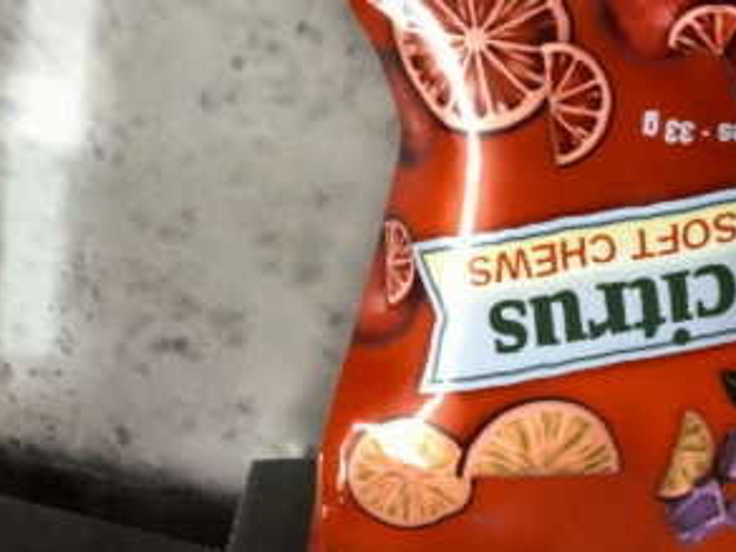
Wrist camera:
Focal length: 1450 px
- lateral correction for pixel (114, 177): left by 0.094 m
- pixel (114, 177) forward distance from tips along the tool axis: 0.124 m
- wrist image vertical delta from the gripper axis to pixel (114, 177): up by 0.008 m
